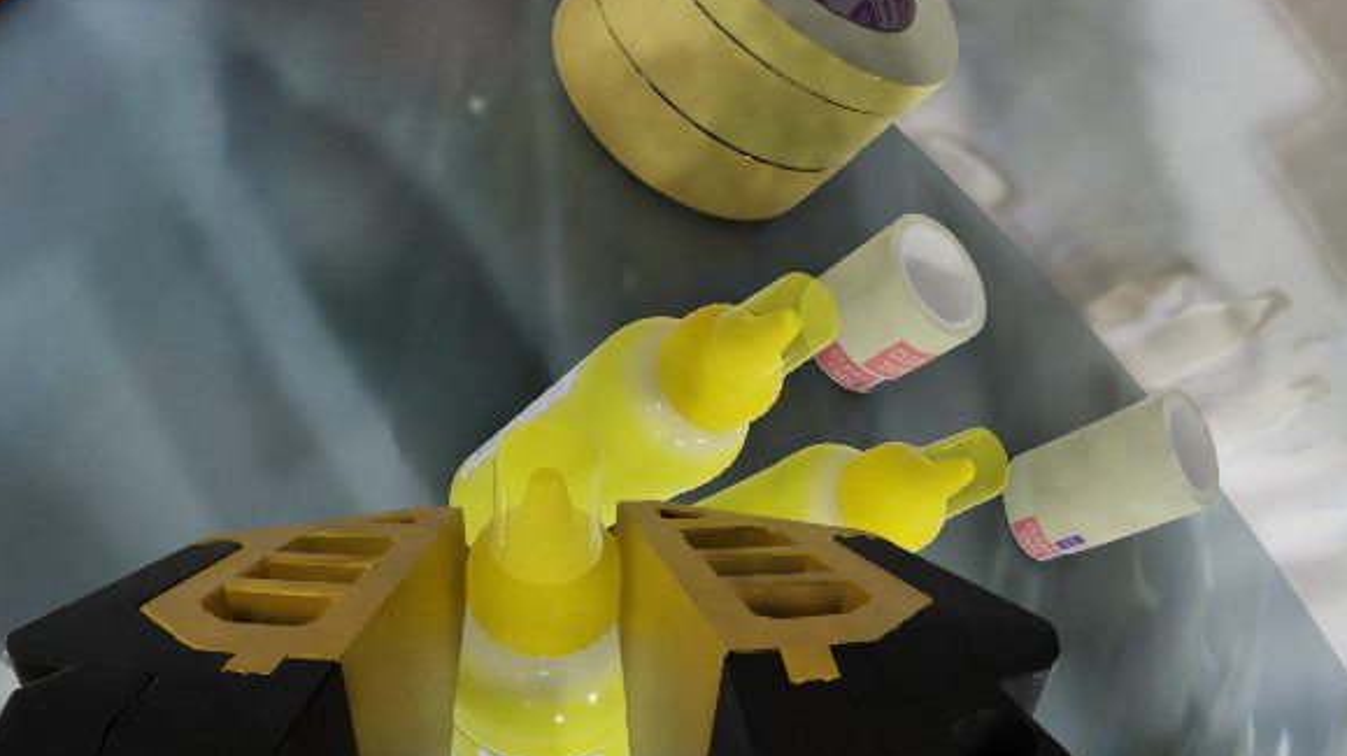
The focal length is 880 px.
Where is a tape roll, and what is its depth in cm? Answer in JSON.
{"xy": [685, 150], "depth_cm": 27.7}
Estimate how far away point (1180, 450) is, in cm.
27.3
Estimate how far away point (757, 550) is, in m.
0.084
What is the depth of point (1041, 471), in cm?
29.6
